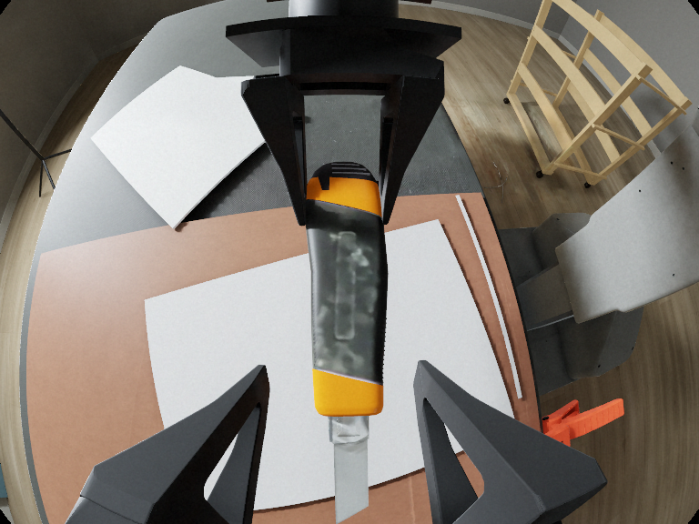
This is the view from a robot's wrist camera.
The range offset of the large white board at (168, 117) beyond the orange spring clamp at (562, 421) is 12.0 cm.
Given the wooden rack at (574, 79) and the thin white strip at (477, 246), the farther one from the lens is the wooden rack.
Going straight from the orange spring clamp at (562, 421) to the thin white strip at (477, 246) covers 19.8 cm.
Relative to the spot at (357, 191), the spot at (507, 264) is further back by 10.5 cm.
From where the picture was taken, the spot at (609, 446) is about 74.1 cm away.
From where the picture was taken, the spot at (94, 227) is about 26.6 cm away.
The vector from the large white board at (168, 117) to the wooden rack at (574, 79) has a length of 141.8 cm.
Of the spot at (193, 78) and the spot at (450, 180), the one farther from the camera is the spot at (193, 78).
